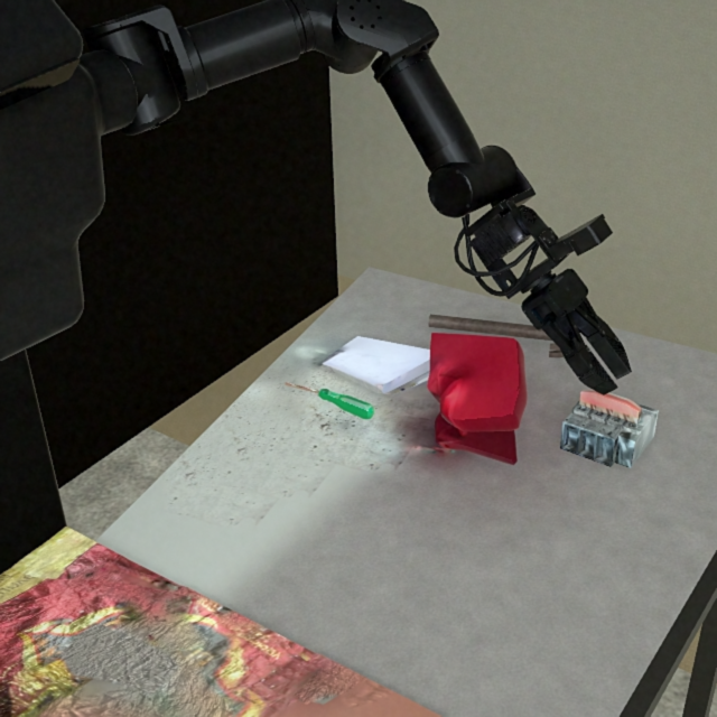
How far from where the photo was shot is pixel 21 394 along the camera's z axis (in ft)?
5.118

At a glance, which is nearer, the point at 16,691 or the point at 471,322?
the point at 16,691

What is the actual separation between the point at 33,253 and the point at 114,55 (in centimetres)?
27.0

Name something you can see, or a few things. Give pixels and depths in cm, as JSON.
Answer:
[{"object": "grey blocky component", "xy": [601, 420], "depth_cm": 143.9}, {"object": "white flat slab", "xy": [359, 356], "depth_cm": 166.7}, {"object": "red angular block", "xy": [471, 390], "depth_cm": 149.7}]

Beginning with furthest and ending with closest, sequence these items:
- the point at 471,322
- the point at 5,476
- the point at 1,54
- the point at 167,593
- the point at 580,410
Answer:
1. the point at 471,322
2. the point at 5,476
3. the point at 580,410
4. the point at 167,593
5. the point at 1,54

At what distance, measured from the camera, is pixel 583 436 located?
1.450m

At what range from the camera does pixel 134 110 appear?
130.2 centimetres

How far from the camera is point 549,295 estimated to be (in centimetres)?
137.1

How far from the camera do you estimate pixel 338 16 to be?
133.3cm

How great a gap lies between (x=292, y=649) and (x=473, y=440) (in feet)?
1.413

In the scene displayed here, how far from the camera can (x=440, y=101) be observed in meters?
1.388

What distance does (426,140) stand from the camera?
1.396 meters

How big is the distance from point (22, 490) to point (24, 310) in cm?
43.9

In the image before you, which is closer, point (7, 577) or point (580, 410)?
point (7, 577)

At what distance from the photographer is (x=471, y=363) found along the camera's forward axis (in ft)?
5.090

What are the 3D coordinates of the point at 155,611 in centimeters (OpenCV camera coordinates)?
(-23.8, 29.6, 120.1)

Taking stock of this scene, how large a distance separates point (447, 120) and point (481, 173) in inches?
3.33

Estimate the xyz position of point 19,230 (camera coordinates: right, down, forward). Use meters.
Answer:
(-0.400, -0.152, 1.211)
